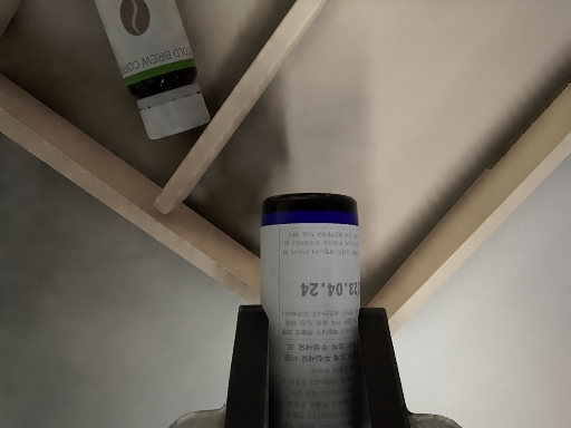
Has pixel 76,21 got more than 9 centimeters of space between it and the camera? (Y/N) Y
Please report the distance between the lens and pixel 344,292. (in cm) 10.9 centimeters
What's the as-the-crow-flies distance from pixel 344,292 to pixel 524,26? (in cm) 12.1 centimeters
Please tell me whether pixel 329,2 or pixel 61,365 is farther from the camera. pixel 61,365
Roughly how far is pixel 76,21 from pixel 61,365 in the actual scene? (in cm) 14.3 centimeters
